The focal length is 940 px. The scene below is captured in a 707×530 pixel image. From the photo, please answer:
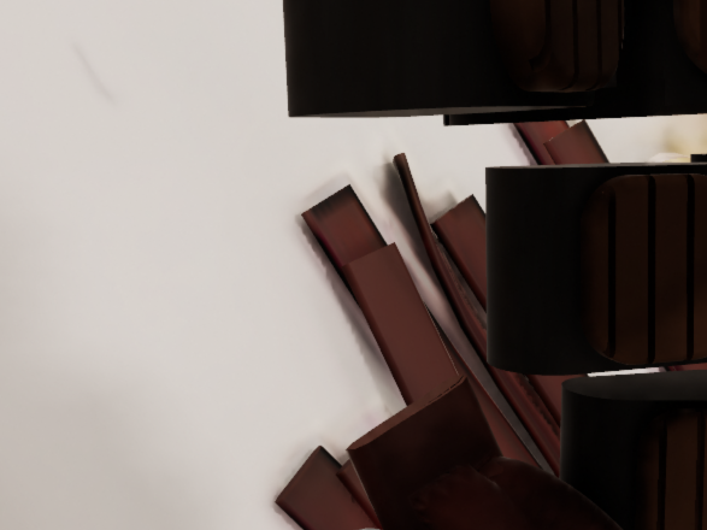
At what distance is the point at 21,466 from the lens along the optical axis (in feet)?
0.619

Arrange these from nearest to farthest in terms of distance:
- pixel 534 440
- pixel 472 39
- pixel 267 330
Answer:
1. pixel 472 39
2. pixel 267 330
3. pixel 534 440

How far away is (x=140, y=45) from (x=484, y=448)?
153 millimetres

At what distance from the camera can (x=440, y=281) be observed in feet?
0.775

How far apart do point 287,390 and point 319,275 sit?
0.030 meters

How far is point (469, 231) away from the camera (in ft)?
0.801

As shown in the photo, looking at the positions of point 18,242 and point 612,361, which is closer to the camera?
point 612,361

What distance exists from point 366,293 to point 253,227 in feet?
0.103

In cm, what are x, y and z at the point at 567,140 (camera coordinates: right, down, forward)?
(6.1, -3.6, 26.9)

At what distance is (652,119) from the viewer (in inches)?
11.69

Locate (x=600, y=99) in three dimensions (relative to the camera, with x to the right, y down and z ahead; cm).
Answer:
(1.8, -1.2, 6.8)

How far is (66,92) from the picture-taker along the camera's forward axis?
0.686 ft

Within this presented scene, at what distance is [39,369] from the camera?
19.4 cm

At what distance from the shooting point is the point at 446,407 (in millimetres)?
100

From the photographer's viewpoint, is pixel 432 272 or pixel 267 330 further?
pixel 432 272

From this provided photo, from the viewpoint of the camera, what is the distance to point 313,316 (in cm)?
22.7
